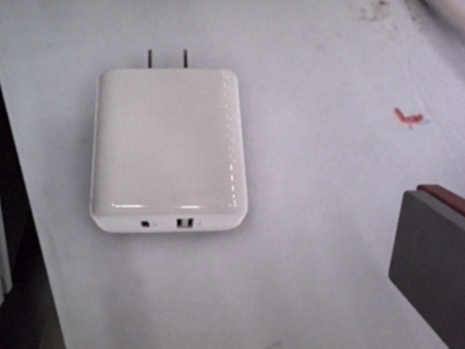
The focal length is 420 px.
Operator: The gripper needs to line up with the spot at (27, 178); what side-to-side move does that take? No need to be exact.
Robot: 2 inches left
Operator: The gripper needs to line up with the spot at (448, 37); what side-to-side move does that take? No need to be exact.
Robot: 4 inches right
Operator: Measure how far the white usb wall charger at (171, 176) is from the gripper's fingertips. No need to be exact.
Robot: 2 inches
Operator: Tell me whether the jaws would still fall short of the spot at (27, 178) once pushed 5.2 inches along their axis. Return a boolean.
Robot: False
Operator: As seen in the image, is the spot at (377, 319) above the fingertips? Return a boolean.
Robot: False
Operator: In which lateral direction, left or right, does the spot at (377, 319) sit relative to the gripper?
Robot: Right
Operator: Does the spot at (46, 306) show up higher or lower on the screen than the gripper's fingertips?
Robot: Lower
